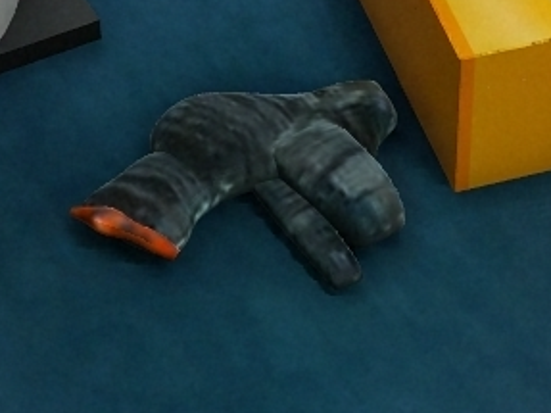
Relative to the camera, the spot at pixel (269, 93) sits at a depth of 1.29 m.
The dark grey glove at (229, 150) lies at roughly 1.24 m from the camera.
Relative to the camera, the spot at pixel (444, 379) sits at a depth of 1.19 m.
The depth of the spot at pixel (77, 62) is 1.30 m.
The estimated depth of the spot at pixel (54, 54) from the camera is 1.30 m.
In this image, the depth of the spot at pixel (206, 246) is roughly 1.23 m.
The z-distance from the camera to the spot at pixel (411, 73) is 1.27 m.
